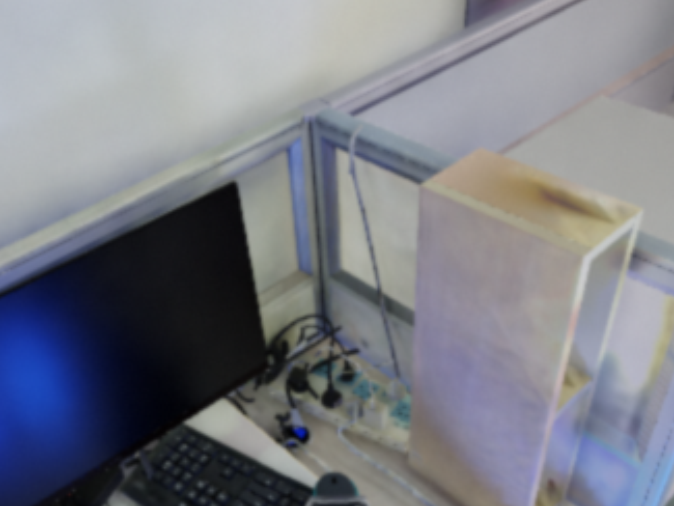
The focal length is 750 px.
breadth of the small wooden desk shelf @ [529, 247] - 0.228 m
